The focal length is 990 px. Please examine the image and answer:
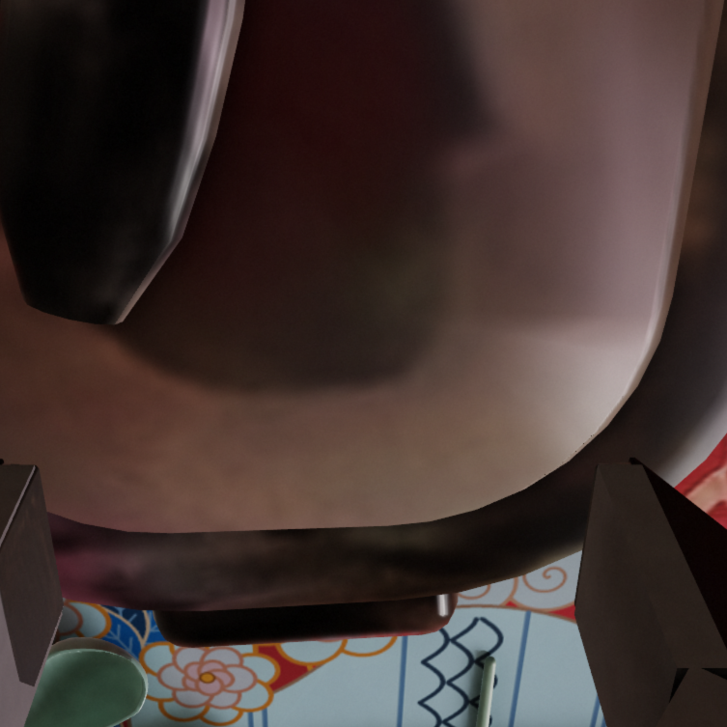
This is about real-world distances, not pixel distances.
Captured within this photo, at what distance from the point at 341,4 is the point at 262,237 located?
40mm

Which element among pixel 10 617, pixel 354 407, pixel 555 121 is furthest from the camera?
pixel 354 407

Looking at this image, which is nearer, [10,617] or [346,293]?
[10,617]

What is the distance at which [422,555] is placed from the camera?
22.4 centimetres

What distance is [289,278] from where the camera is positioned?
6.72 inches

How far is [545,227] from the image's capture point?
0.562 ft

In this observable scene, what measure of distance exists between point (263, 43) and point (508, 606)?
0.22m

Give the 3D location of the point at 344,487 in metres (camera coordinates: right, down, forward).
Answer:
(-0.004, 0.025, 0.201)

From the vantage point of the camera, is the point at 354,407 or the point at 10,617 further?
the point at 354,407

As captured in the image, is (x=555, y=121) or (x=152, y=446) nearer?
(x=555, y=121)

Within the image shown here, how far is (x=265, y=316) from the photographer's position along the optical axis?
174 millimetres

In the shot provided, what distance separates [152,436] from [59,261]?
0.166 feet

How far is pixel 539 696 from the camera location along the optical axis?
347 millimetres

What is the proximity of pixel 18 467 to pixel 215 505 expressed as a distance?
0.07 metres

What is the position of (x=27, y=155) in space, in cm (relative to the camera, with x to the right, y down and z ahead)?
(-4.8, -3.0, 14.0)

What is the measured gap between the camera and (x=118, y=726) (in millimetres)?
345

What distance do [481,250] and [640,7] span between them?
0.05 m

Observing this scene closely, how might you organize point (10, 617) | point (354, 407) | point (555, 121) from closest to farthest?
1. point (10, 617)
2. point (555, 121)
3. point (354, 407)

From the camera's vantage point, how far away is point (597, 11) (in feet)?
0.50

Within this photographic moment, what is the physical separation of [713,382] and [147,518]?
0.12 m

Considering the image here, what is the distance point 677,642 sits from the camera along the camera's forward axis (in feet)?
0.35

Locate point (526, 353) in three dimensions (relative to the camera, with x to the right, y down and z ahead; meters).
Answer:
(0.030, -0.002, 0.185)

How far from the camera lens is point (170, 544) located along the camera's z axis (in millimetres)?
219
